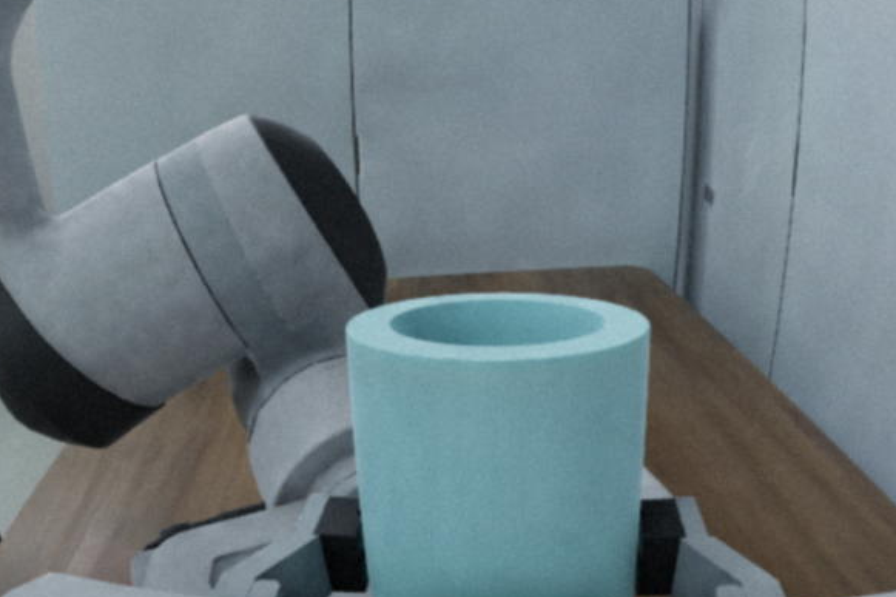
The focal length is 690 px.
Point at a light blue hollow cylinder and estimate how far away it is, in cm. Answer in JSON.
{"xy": [505, 426], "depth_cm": 11.6}
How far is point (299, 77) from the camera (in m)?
0.719
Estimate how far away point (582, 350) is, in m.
0.119
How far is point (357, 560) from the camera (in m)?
0.144
